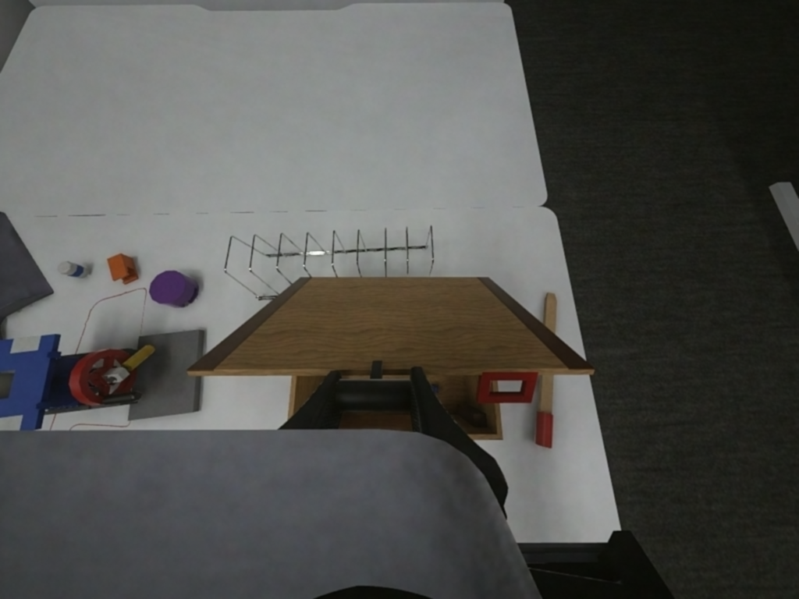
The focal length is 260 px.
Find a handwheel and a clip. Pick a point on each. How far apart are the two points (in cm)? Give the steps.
Handwheel: pixel (82, 384), depth ~ 32.1 cm
Clip: pixel (121, 270), depth ~ 45.0 cm
Offset in the image plane ~ 18.0 cm
Depth offset = 45.0 - 32.1 = 12.9 cm
Distance = sqrt(offset in the image plane**2 + depth offset**2) = sqrt(18.0**2 + 12.9**2) = 22.1 cm
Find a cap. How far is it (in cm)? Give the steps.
Position in the image: (168, 295)
Edges: (169, 306), (178, 272)
Apparent size = sqrt((178 - 169)**2 + (306 - 272)**2) = 35 px
True size ~ 6.0 cm
Distance = focal length * true size / apparent size = 260 * 6.0 / 35 = 44.6 cm
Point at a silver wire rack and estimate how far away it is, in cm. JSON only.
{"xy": [292, 254], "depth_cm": 48.0}
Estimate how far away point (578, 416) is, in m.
0.417
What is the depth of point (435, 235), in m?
0.497
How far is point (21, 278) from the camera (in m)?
0.464
